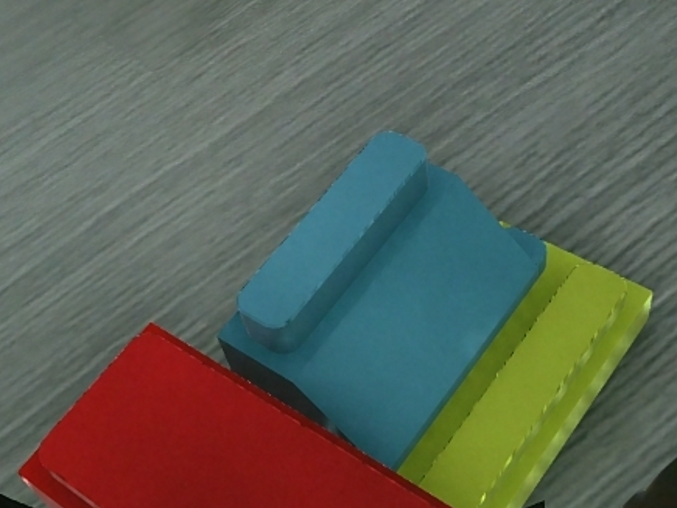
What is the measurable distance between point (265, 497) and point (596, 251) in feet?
0.32

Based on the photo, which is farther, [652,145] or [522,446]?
[652,145]

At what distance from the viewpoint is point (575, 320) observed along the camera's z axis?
19.3 cm

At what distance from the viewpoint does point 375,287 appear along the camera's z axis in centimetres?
18.0

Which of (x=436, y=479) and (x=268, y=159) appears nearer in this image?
(x=436, y=479)

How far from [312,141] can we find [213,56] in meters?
0.04

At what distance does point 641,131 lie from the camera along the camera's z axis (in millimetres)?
235

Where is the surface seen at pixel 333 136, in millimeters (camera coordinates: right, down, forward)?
(-1, -26, 246)

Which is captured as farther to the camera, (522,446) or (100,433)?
(522,446)

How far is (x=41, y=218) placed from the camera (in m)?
0.24

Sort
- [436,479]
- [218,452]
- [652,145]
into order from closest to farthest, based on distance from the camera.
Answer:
[218,452] → [436,479] → [652,145]

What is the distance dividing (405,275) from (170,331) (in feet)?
0.20

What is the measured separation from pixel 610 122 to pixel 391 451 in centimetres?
9.8

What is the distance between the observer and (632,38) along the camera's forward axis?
0.25 m

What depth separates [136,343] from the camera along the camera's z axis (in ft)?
0.56

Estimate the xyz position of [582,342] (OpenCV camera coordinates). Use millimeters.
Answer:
(42, 15, 190)

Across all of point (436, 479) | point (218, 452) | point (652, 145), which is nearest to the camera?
point (218, 452)

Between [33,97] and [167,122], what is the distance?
3.8 centimetres

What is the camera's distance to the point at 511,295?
0.19 meters

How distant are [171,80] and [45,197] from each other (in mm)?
43

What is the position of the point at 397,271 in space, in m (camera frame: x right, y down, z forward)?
(0.010, 0.003, 0.183)

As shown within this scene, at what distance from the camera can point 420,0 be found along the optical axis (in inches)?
10.53

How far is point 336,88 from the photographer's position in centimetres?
25.5
